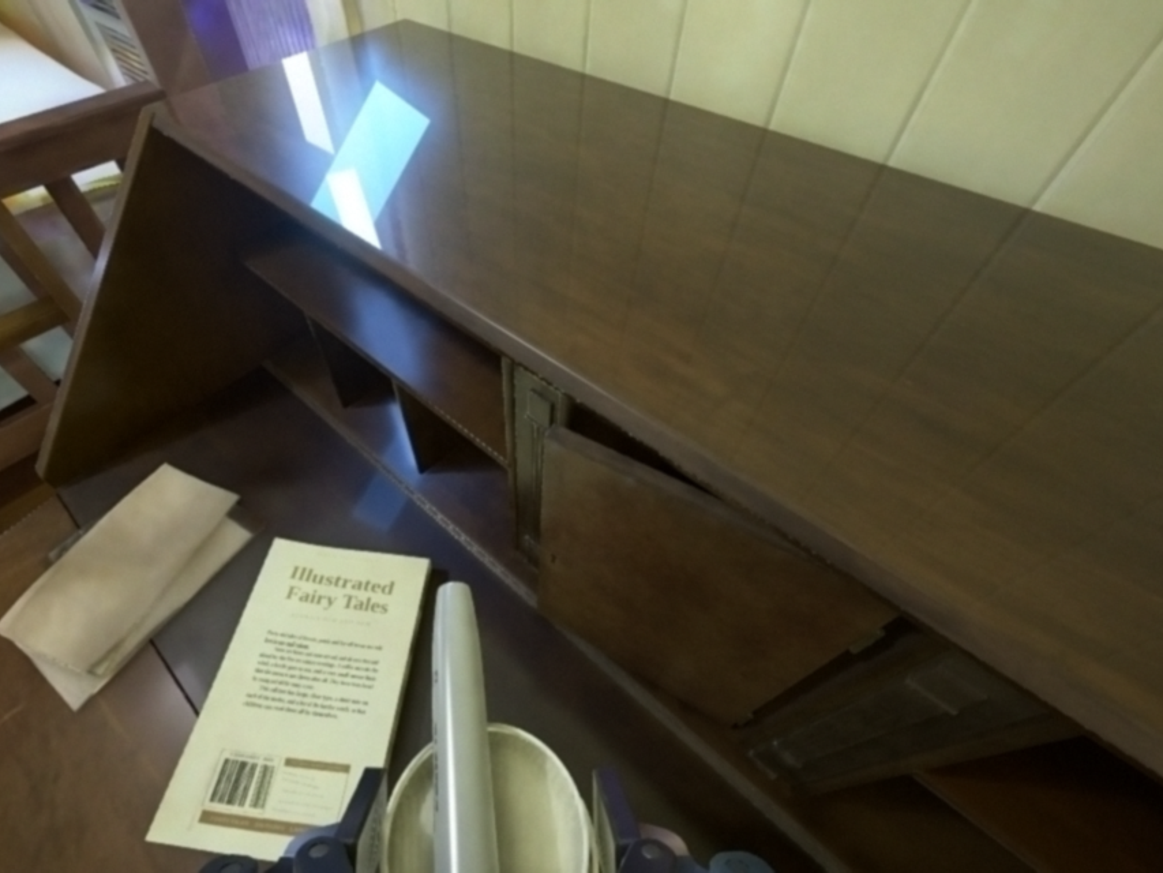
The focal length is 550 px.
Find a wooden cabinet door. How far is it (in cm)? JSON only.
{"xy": [610, 579], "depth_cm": 31.3}
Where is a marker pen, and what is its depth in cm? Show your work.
Position in the image: (450, 692)
Opposite edges: (432, 730), (486, 726)
Apparent size = √((486 - 432)² + (730 - 726)²) = 54 px
True size ≈ 1.6 cm
Depth = focal length · true size / apparent size = 550 · 1.6 / 54 = 16.3 cm
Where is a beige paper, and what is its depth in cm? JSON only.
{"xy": [86, 621], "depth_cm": 42.5}
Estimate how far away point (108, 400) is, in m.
0.51
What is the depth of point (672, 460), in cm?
21.4
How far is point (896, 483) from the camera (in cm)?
19.7
